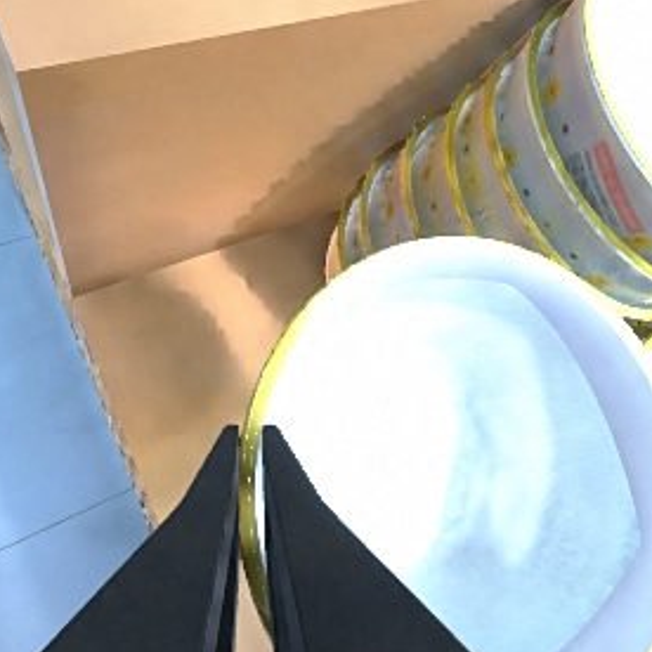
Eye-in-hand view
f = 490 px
Depth ordering question: the point at [646, 516] in front of the point at [164, 558] relative to the camera? Return a boolean. -> False
How far would I have to move to get from the point at [610, 577] to the point at [646, 516] in a straight line (inches)? -> I get 0.7 in.
Roughly how much farther back than the point at [317, 353] is the point at [478, 457] (inches)? -> Just about 1.2 in.
